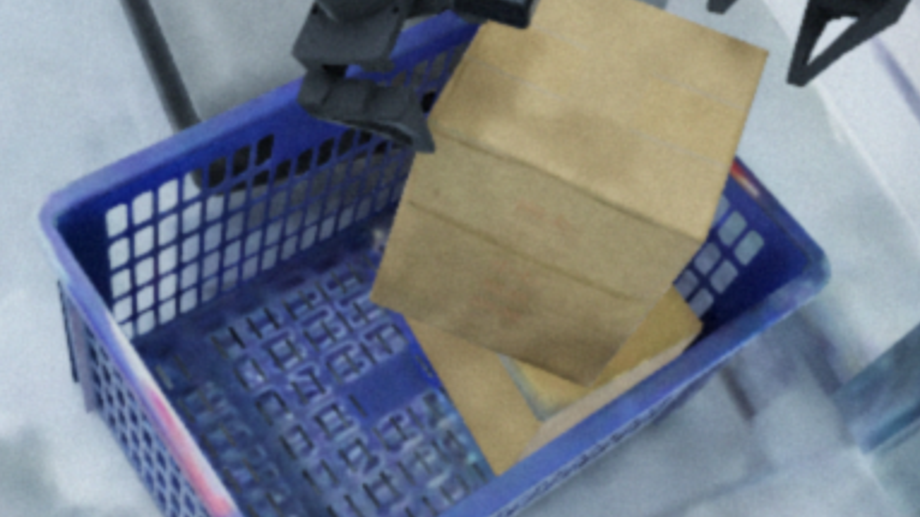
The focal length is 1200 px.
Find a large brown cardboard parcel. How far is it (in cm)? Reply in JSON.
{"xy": [556, 195], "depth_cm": 75.1}
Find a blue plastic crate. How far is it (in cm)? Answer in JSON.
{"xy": [82, 256], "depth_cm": 87.9}
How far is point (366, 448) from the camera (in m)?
1.044
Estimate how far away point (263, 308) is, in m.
1.094
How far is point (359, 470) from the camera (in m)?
1.031
